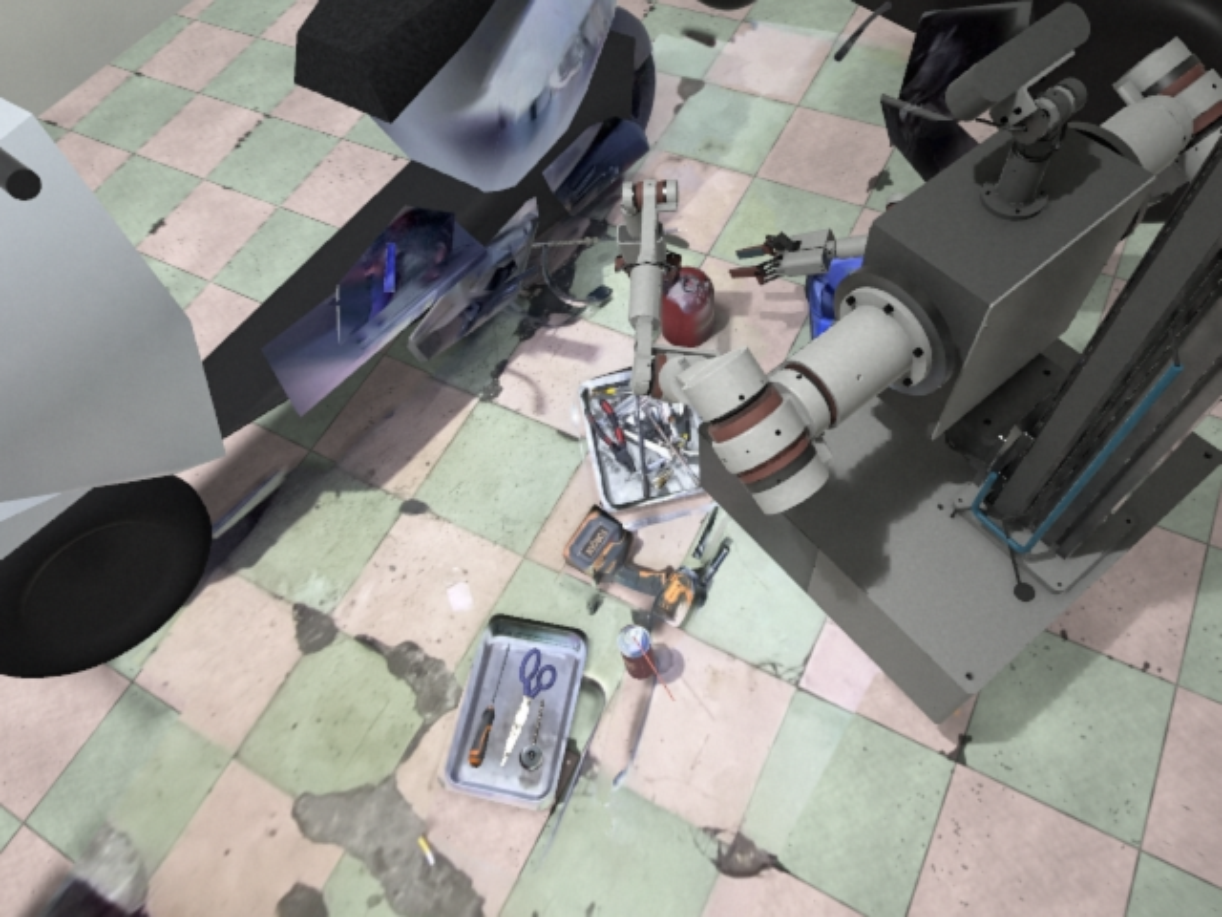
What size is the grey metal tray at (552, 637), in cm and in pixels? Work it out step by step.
True span ~ 33.1 cm
Edge pixels: (492, 800), (534, 619)
Span in pixels = sqrt((534 - 492)**2 + (800 - 619)**2) = 186 px
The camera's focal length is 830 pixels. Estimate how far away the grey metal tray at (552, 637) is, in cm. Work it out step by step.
Depth = focal length * true span / span in pixels = 830 * 33.1 / 186 = 147.7 cm
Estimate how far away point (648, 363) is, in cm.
125.7
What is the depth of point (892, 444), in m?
1.300
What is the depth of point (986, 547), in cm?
120.2
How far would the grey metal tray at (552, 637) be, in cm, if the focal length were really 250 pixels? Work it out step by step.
Depth = focal length * true span / span in pixels = 250 * 33.1 / 186 = 44.5 cm
